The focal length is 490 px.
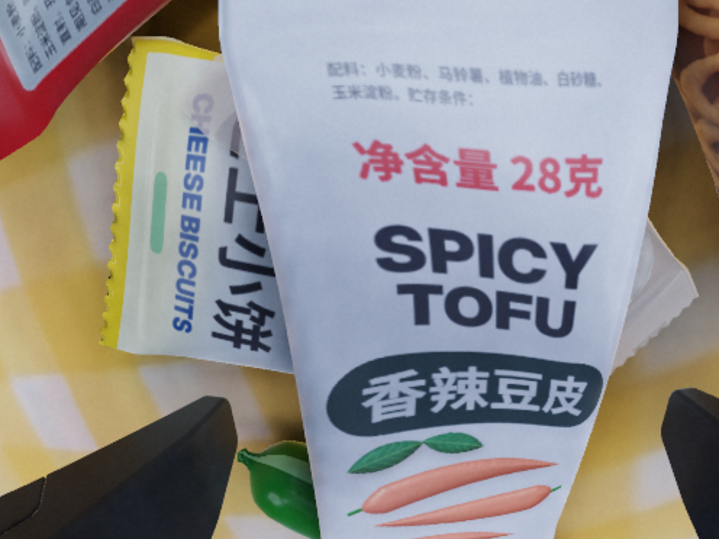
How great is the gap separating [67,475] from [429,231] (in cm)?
5.6

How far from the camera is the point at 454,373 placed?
72 millimetres

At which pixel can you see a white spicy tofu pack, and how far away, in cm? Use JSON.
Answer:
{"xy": [539, 94], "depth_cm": 5.3}

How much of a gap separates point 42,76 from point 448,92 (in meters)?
0.070

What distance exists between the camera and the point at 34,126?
7.4 cm

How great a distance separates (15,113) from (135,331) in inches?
1.87

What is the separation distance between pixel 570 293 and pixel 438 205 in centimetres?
2.3

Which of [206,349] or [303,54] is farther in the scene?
[206,349]

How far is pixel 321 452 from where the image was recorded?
3.07 inches

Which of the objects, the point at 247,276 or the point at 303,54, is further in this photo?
the point at 247,276

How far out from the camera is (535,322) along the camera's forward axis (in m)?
0.067

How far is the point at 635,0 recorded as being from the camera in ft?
0.161

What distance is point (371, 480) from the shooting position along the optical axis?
0.263ft

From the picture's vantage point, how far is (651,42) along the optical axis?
0.168 ft

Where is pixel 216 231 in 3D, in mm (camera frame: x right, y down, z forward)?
(-24, -6, 80)

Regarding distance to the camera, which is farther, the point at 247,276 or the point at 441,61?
the point at 247,276

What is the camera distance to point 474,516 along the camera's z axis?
8.7 centimetres

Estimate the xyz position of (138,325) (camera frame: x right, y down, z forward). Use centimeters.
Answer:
(-4.4, 1.2, 8.9)
